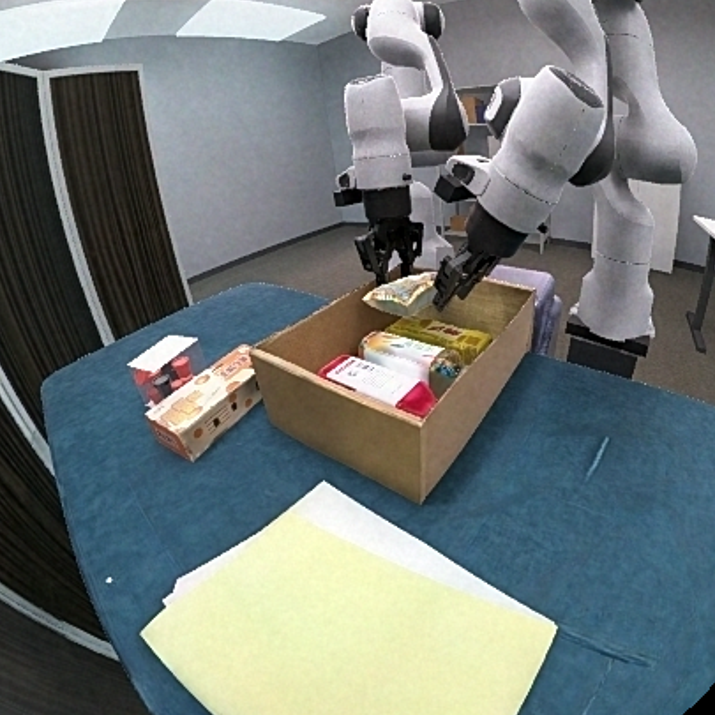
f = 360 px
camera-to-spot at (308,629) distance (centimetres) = 24.3
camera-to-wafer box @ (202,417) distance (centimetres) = 44.4
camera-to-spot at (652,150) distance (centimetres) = 34.8
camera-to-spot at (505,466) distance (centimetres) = 38.6
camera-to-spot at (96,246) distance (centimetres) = 113.4
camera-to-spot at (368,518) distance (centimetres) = 34.9
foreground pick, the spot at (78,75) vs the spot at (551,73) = spot at (551,73)
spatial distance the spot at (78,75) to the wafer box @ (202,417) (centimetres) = 153.2
